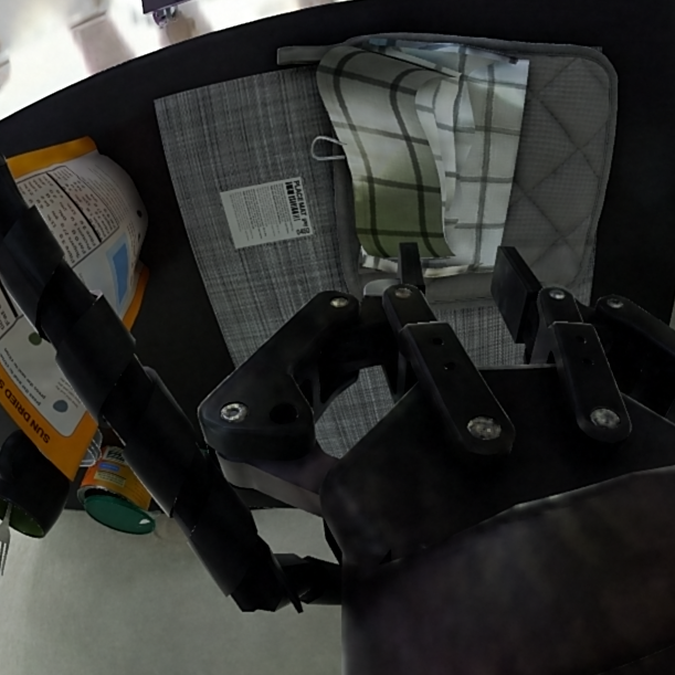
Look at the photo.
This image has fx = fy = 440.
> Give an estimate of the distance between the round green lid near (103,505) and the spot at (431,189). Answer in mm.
466
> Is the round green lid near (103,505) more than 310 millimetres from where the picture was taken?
Yes.
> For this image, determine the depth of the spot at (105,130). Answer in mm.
265
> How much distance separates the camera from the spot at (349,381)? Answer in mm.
128
